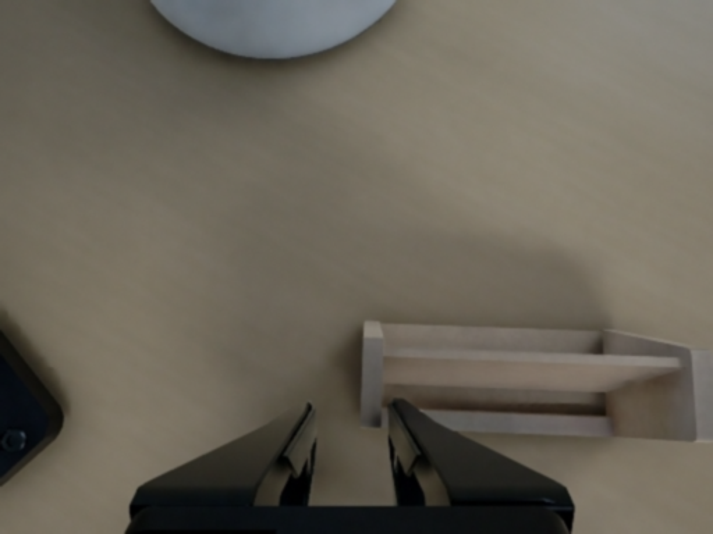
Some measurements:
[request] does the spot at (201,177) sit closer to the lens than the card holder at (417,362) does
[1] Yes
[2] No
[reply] [2] No
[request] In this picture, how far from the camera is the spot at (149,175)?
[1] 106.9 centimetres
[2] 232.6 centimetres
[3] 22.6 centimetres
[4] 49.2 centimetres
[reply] [3] 22.6 centimetres
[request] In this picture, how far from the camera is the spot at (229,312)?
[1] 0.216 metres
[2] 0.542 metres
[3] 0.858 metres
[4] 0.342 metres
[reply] [1] 0.216 metres
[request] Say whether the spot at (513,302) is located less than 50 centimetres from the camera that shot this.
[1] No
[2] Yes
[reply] [2] Yes
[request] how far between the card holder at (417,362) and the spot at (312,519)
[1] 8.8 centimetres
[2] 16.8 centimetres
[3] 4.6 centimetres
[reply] [1] 8.8 centimetres
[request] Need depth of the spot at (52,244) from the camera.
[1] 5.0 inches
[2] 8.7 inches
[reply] [2] 8.7 inches
